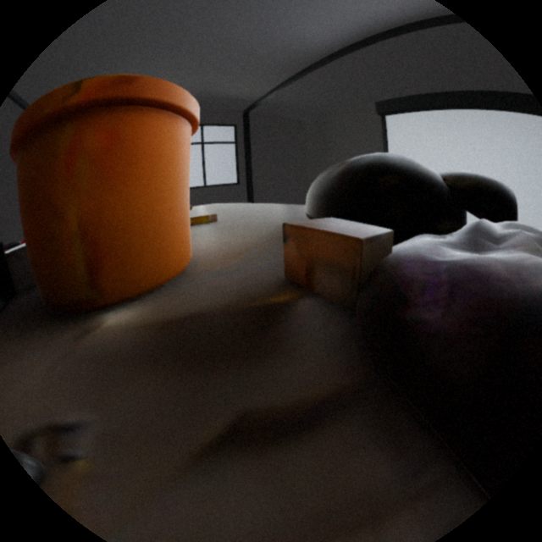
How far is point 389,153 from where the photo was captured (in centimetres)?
14.0

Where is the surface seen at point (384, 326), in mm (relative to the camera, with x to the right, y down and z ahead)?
(26, 13, 44)

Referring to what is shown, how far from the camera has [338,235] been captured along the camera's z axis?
65 mm

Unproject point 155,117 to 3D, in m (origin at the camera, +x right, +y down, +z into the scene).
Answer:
(-0.051, -0.068, 0.070)

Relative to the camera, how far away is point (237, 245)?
16.4 centimetres

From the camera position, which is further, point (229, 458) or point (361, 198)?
point (361, 198)

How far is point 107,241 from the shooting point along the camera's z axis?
69 millimetres

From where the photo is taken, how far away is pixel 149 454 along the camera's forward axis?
0.083 ft

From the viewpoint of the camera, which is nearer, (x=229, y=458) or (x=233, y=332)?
(x=229, y=458)

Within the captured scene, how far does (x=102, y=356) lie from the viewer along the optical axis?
0.049 metres

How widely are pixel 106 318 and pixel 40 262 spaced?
44 mm

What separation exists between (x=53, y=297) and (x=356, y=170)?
195 millimetres

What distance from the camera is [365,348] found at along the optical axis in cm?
5.2

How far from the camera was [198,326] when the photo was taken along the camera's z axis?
6.6 centimetres

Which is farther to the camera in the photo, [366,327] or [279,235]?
[279,235]

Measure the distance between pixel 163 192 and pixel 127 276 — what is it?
4.0 centimetres

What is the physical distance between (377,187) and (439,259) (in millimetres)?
80
